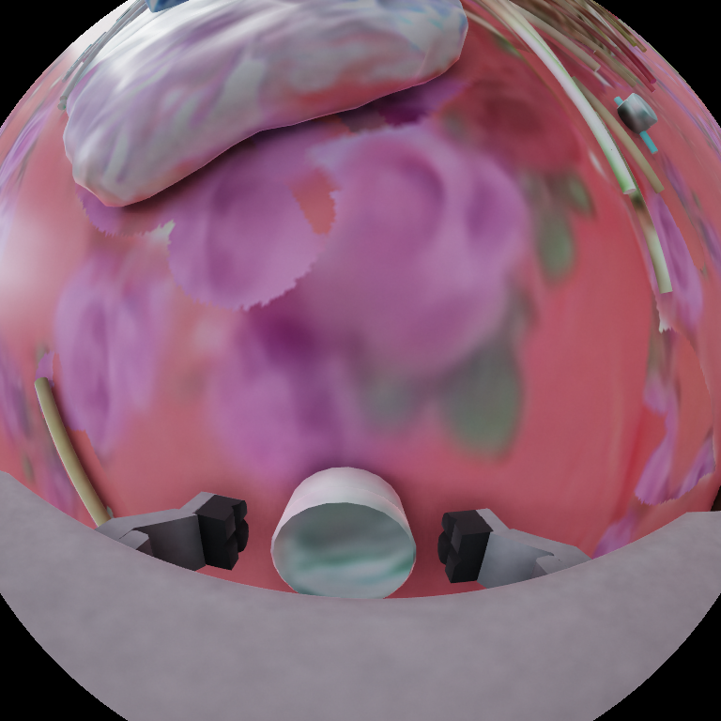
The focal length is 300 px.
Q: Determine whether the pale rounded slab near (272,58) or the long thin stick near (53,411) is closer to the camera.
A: the pale rounded slab
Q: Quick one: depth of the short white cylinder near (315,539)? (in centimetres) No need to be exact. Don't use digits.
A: seven centimetres
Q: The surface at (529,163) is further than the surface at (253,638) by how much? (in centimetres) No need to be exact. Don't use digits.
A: eight centimetres
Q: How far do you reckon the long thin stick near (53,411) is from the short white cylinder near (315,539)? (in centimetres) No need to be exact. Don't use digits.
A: fourteen centimetres
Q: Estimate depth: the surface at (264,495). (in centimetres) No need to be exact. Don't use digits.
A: nine centimetres
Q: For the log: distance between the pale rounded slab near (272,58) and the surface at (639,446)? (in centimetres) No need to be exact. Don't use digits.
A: twenty-three centimetres
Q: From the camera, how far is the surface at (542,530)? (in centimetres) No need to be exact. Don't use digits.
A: nine centimetres
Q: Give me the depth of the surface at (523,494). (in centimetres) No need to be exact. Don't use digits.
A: ten centimetres
